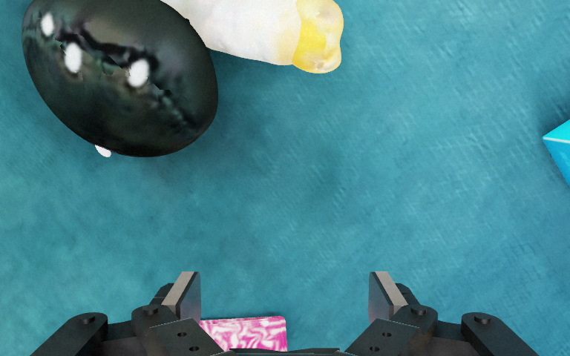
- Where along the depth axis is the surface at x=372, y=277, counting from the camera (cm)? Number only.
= 19.1
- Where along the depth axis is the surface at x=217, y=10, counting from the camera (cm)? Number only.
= 20.3
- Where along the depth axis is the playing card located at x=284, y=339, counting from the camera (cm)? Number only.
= 27.5
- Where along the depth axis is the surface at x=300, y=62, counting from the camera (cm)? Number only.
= 20.2
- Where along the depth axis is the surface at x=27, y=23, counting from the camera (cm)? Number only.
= 19.0
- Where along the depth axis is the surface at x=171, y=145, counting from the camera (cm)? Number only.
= 21.2
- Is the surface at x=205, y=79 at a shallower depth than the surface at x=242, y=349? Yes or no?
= no
